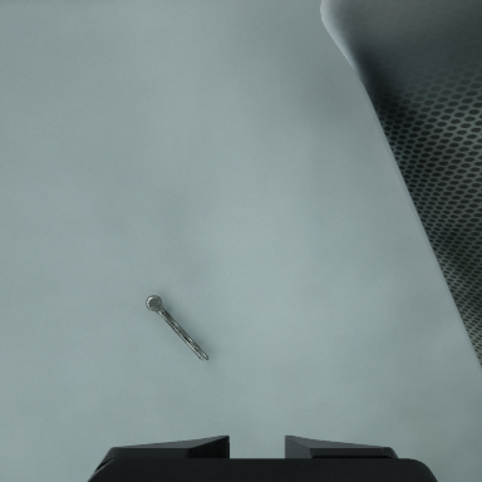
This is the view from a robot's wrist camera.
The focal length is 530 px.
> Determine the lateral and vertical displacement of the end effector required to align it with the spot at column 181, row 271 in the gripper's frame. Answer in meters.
left by 0.033, then up by 0.059
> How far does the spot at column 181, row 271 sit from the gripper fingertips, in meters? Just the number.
0.082
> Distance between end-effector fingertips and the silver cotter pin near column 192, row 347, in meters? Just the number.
0.063
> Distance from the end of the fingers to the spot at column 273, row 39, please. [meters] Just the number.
0.163
